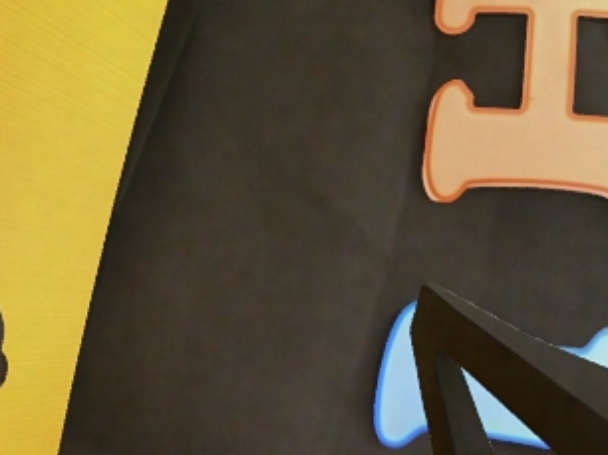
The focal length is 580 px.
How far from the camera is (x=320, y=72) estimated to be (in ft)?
2.485

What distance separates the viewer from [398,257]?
689mm

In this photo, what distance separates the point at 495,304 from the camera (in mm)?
638

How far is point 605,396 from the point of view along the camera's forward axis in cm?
6.9

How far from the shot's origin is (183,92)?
806mm

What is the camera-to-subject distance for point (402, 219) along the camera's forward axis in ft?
2.298

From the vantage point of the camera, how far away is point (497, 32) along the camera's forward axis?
0.684 meters

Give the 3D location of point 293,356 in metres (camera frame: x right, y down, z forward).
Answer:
(-0.010, 0.149, 0.653)

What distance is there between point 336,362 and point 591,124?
0.408 metres

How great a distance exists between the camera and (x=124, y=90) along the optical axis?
65.1cm

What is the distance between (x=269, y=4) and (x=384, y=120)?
253 mm

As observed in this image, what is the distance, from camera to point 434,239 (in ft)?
2.237

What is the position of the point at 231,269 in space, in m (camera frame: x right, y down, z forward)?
(-0.087, 0.051, 0.696)

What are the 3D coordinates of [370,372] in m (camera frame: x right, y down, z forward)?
(0.079, 0.168, 0.654)
